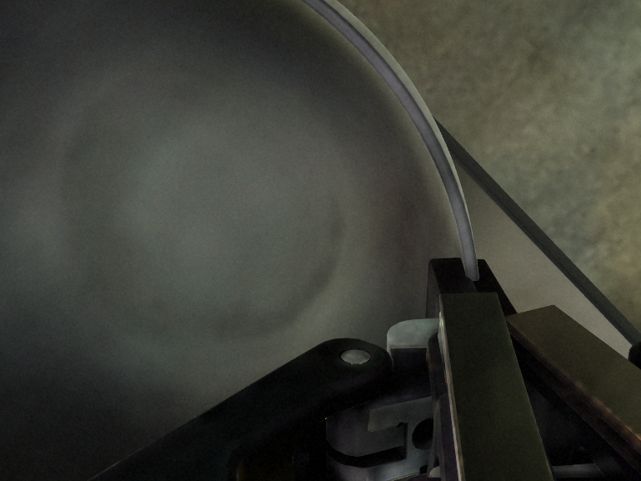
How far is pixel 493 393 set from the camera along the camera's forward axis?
3.75 inches

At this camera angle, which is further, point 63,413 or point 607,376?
point 63,413

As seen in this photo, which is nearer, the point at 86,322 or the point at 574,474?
the point at 574,474

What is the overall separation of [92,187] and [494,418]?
0.598 ft

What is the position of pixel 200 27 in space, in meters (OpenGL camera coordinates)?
(-0.033, 0.059, -0.209)

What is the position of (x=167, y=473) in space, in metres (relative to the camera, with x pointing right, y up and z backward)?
(-0.019, -0.029, -0.093)

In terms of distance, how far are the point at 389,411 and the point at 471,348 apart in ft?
0.064

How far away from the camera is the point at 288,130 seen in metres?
0.221

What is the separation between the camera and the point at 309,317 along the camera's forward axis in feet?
0.784

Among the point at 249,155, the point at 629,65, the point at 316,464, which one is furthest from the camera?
the point at 629,65

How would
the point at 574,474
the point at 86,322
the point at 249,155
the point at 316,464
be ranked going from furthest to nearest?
the point at 86,322 > the point at 249,155 > the point at 316,464 > the point at 574,474

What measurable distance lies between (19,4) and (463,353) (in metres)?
0.154

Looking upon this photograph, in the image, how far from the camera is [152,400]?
0.817ft

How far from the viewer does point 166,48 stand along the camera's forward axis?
0.217 meters

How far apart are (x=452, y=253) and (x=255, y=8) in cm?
8.1

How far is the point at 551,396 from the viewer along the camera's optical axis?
10.8cm

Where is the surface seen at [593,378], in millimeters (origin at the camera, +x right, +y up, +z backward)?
(36, -18, -99)

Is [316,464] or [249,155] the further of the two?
[249,155]

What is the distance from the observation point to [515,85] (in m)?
0.927

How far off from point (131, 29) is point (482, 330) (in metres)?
0.146

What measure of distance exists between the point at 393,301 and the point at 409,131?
56 millimetres

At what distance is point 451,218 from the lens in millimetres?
173

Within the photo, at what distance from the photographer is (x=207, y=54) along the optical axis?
216mm
